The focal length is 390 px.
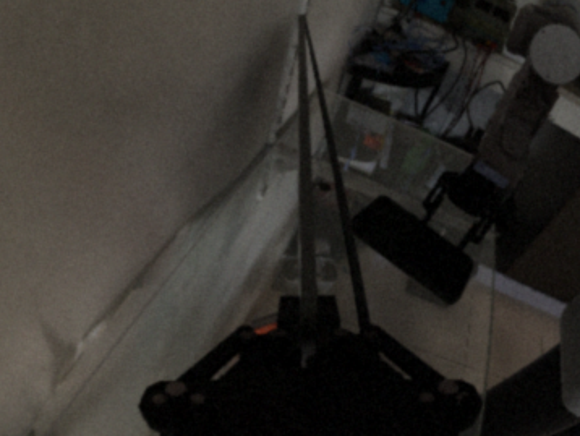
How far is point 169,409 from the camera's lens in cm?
9.1

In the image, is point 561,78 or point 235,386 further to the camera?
point 561,78

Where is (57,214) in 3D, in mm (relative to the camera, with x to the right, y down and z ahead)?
(-132, 2, 198)

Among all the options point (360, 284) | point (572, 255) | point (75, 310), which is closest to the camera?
point (360, 284)

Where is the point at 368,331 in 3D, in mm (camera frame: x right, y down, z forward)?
(26, 39, 128)

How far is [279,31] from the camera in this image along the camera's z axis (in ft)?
1.297

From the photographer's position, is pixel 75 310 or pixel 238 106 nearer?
pixel 75 310

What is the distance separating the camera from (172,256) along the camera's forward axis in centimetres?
40.2

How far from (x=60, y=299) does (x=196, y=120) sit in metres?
0.179

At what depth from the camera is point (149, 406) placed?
3.58 inches

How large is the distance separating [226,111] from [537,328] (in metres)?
1.778

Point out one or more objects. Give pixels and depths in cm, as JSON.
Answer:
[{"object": "black power bank", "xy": [396, 240], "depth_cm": 45.4}]

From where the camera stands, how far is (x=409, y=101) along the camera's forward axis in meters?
1.757

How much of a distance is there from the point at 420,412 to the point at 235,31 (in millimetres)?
306

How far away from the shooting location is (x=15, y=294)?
0.606 ft

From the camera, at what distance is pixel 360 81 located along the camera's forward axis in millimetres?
1192

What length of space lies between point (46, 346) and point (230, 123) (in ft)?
0.896

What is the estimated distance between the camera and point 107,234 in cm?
26.0
